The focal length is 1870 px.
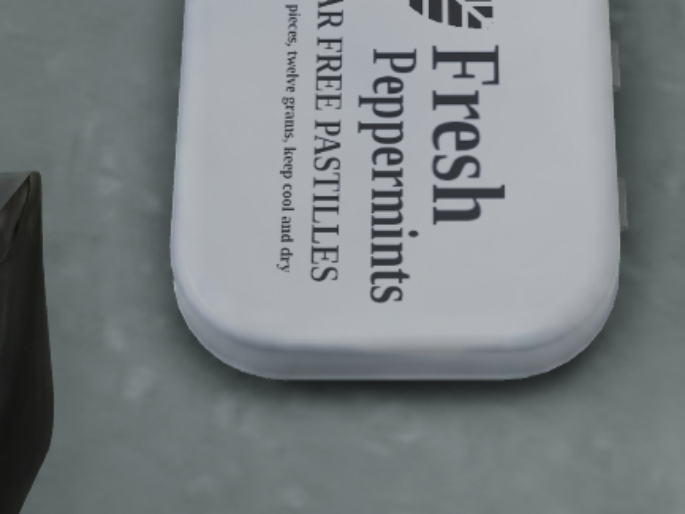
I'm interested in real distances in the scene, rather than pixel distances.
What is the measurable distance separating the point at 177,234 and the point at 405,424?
0.108 feet

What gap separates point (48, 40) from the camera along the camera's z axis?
0.749ft

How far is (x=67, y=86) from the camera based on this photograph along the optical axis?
0.23 metres

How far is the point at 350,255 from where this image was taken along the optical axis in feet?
0.66

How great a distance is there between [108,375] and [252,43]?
0.133 feet

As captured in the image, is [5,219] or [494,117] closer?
[5,219]

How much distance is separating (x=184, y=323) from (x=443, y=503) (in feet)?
0.12

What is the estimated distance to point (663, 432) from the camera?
205 mm

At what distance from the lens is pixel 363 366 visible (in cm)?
20.1

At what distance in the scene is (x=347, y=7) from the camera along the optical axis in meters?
0.21

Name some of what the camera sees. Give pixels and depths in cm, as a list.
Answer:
- small white case (475, 62): 20.8 cm

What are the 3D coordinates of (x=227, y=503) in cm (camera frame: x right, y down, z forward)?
(-1.3, 2.7, 20.4)

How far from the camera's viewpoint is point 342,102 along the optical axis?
0.21 metres

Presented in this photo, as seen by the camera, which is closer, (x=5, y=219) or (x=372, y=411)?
(x=5, y=219)

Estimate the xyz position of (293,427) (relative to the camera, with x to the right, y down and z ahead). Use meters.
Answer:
(-0.005, 0.019, 0.207)

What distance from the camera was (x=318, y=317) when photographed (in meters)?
0.20

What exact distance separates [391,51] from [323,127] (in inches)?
0.48
